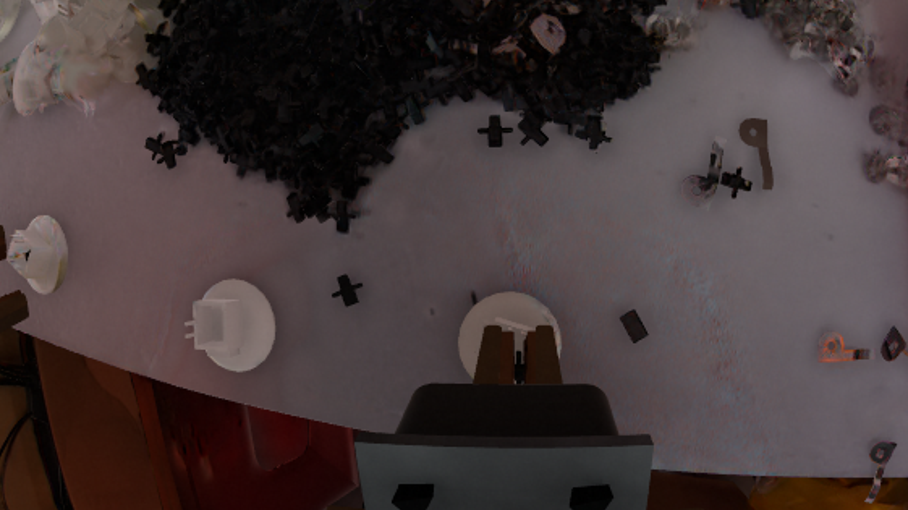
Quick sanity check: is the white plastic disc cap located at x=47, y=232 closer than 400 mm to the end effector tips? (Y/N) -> Y.
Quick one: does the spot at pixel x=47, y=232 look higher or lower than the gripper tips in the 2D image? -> Higher.
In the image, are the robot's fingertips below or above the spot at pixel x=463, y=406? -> Above.
